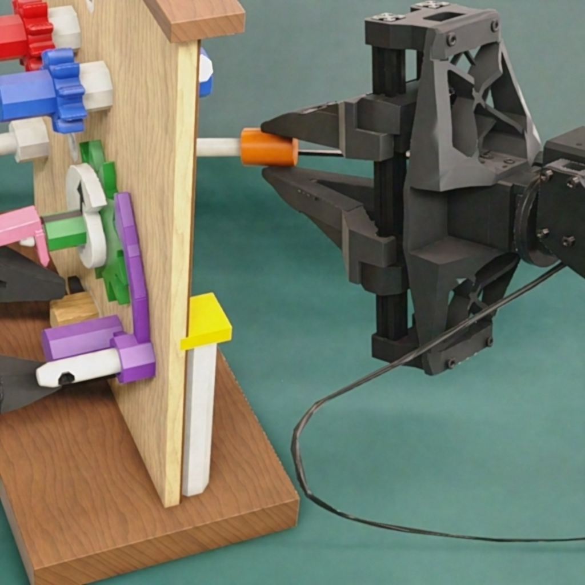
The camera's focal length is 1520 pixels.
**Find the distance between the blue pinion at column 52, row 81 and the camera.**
The camera is 591mm from the blue pinion at column 52, row 81.

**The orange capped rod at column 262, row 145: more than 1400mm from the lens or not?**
nope

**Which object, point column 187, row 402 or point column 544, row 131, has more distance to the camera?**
Farther: point column 544, row 131

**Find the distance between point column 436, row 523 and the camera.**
Its depth is about 691mm.

